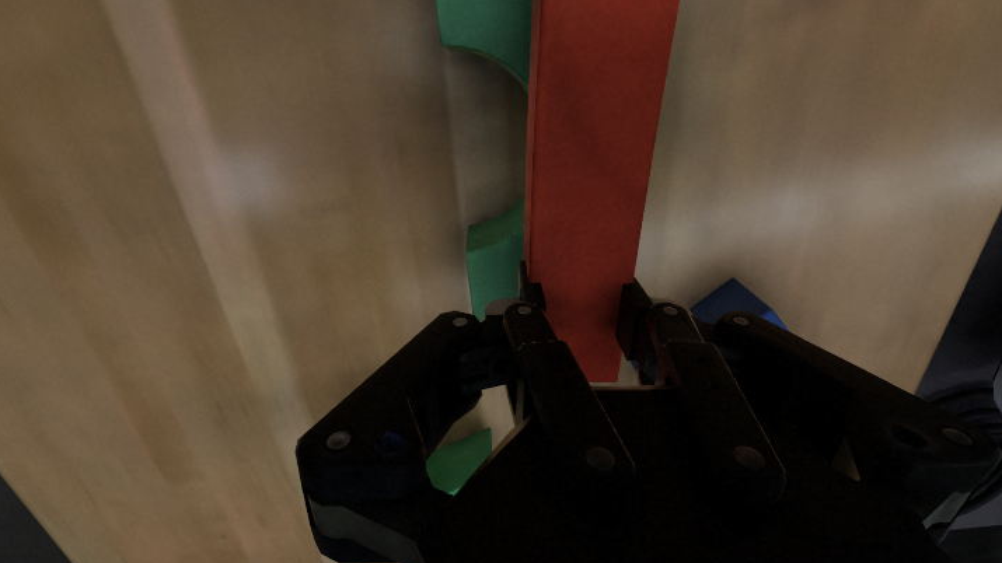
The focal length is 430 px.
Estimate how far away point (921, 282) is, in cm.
24.9
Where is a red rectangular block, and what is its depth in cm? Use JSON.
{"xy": [599, 41], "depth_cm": 11.5}
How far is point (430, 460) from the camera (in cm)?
27.9
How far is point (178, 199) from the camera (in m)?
0.205
